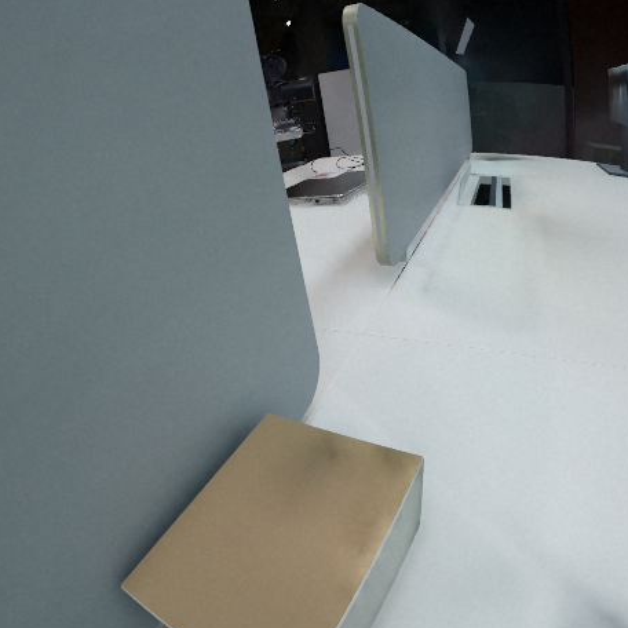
**Question:** Figure out whether pixel x=620, y=577 or the laptop at x=343, y=192 is nearer the camera.
**Answer:** pixel x=620, y=577

**Question:** What depth does the camera see pixel x=537, y=339 at?
**Answer:** approximately 34.3cm

**Question:** How far back from the lens is pixel x=364, y=362?
**Answer:** approximately 35.9cm

**Question:** what is distance of pixel x=83, y=255 to the camera
**Answer:** approximately 12.4cm

**Question:** In terms of distance from the camera, by what margin does pixel x=489, y=412 exceed pixel x=267, y=350?
**Answer:** approximately 4.1cm

**Question:** Is pixel x=354, y=262 more distant from the camera than 80cm?
**Answer:** no

**Question:** The laptop at x=343, y=192 from pixel x=267, y=350, distance?
**Answer:** approximately 74.2cm

